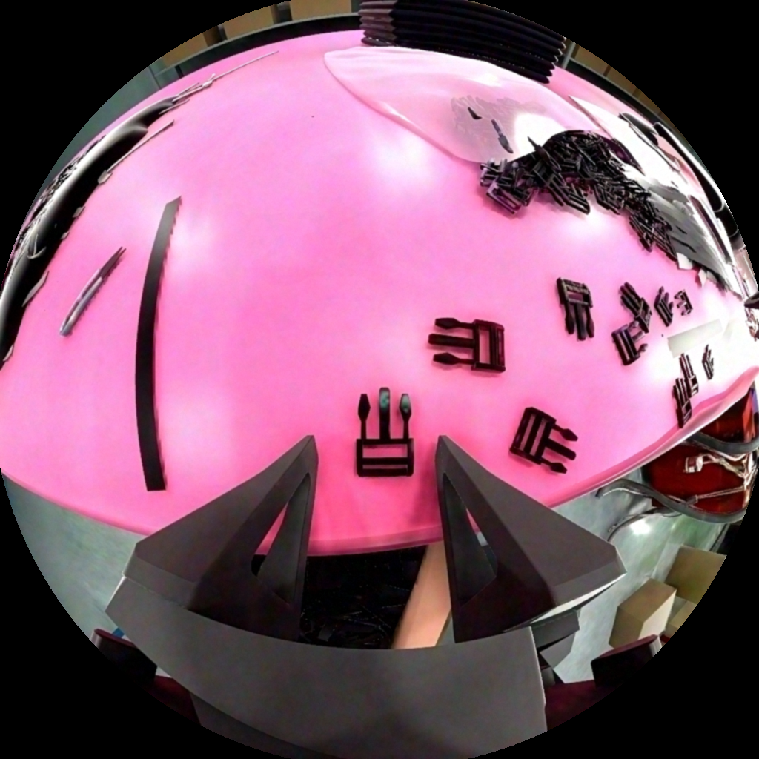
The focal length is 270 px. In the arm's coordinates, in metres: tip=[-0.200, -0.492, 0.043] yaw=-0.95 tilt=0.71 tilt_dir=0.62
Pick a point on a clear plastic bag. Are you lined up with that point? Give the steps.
Clear plastic bag: pixel (395, 81)
Going straight down, the gripper lands at: (376, 447)
Offset right in the picture ≈ 0.016 m
Offset up in the picture ≈ 0.320 m
Picture right, in the arm's axes = (cos(yaw), sin(yaw)) = (cos(-0.95), sin(-0.95)) = (0.582, -0.813)
Picture up, in the arm's axes = (-sin(yaw), cos(yaw)) = (0.813, 0.582)
Move = offset right × picture right + offset up × picture up = 0.016 × (0.582, -0.813) + 0.320 × (0.813, 0.582) = (0.269, 0.173) m
Target = tip + move = (-0.200, -0.492) + (0.269, 0.173) = (0.069, -0.319) m
Distance to move = √(0.269² + 0.173²) = 0.320 m
Lined up (within 0.02 m)? 0.320 ≥ 0.02, so no
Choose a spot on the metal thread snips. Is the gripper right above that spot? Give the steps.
Metal thread snips: pixel (92, 284)
Going straight down, the gripper lands at: (376, 447)
Offset right in the picture ≈ -0.245 m
Offset up in the picture ≈ 0.110 m
Picture right, in the arm's axes = (cos(yaw), sin(yaw)) = (cos(-0.95), sin(-0.95)) = (0.582, -0.813)
Picture up, in the arm's axes = (-sin(yaw), cos(yaw)) = (0.813, 0.582)
Move = offset right × picture right + offset up × picture up = -0.245 × (0.582, -0.813) + 0.110 × (0.813, 0.582) = (-0.053, 0.263) m
Target = tip + move = (-0.200, -0.492) + (-0.053, 0.263) = (-0.253, -0.229) m
Distance to move = √((-0.053)² + 0.263²) = 0.268 m
Lined up (within 0.02 m)? 0.268 ≥ 0.02, so no
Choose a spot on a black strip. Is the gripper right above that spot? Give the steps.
Black strip: pixel (155, 270)
Going straight down, the gripper lands at: (376, 447)
Offset right in the picture ≈ -0.146 m
Offset up in the picture ≈ 0.101 m
Picture right, in the arm's axes = (cos(yaw), sin(yaw)) = (cos(-0.95), sin(-0.95)) = (0.582, -0.813)
Picture up, in the arm's axes = (-sin(yaw), cos(yaw)) = (0.813, 0.582)
Move = offset right × picture right + offset up × picture up = -0.146 × (0.582, -0.813) + 0.101 × (0.813, 0.582) = (-0.003, 0.177) m
Target = tip + move = (-0.200, -0.492) + (-0.003, 0.177) = (-0.203, -0.315) m
Distance to move = √((-0.003)² + 0.177²) = 0.177 m
Lined up (within 0.02 m)? 0.177 ≥ 0.02, so no
